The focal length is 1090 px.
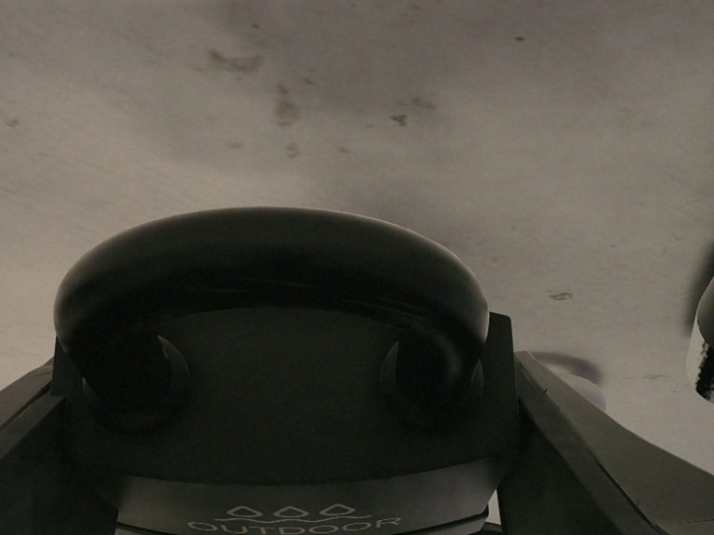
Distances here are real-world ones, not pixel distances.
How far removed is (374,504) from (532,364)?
0.027 meters

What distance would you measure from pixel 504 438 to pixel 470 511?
34 millimetres

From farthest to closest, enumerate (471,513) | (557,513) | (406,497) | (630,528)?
(471,513) > (406,497) > (557,513) > (630,528)

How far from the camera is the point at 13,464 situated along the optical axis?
0.353ft

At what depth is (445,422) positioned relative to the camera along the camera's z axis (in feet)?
0.403

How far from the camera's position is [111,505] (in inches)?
5.67

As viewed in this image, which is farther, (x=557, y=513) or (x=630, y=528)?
(x=557, y=513)

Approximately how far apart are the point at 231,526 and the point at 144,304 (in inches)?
2.40

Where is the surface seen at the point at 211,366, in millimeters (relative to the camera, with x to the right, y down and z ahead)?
(-17, 12, 127)

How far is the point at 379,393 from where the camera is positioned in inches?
4.97

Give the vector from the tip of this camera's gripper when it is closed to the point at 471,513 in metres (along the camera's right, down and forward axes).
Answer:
(0.025, 0.026, 0.010)

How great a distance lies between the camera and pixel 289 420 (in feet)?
0.410

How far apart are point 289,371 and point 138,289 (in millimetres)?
38

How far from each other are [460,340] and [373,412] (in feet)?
0.085

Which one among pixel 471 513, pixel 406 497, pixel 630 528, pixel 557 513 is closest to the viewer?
pixel 630 528

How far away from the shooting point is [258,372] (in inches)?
5.01

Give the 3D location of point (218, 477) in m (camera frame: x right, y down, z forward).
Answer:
(-0.016, 0.024, 0.122)

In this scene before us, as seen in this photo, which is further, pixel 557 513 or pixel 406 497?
pixel 406 497

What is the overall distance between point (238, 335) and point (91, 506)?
0.096 ft

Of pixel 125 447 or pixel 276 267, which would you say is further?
pixel 125 447

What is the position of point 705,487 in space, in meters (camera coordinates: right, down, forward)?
(0.031, 0.019, 0.095)

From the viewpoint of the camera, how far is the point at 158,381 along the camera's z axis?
11.8 cm

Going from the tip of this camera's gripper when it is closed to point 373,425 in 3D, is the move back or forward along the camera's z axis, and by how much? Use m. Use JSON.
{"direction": "back", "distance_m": 0.021}

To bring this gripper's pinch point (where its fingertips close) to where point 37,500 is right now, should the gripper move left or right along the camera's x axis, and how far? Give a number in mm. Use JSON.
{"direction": "left", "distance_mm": 25}

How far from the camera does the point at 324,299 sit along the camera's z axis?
9.2 cm

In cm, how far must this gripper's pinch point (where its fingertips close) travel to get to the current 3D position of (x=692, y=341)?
15.8

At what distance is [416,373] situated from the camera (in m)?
0.113
